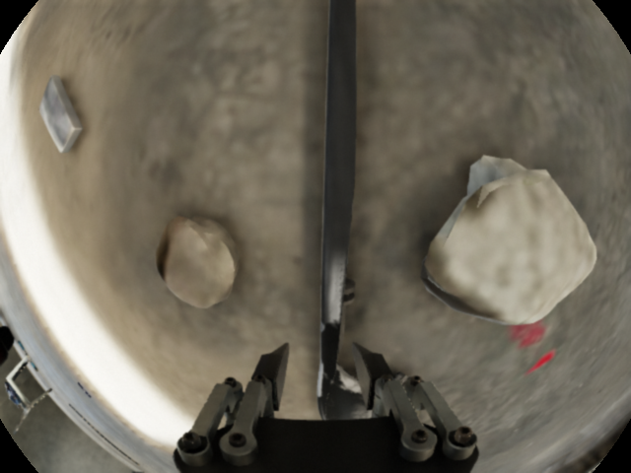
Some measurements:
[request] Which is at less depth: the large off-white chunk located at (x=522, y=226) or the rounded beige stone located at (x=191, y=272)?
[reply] the large off-white chunk
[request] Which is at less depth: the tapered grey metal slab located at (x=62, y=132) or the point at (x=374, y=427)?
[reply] the point at (x=374, y=427)
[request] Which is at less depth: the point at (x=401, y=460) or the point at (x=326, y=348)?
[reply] the point at (x=401, y=460)
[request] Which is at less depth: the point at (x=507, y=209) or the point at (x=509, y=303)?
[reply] the point at (x=507, y=209)
